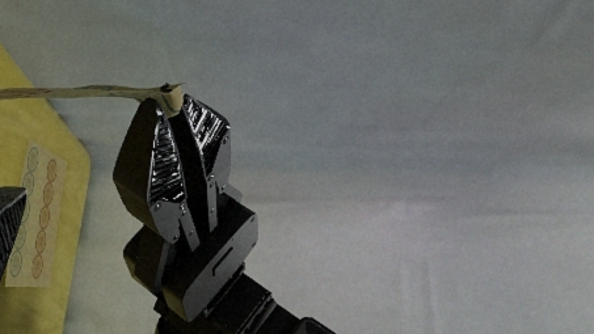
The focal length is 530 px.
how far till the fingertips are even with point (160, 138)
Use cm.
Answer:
6
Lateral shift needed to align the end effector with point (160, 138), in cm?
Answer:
right by 4
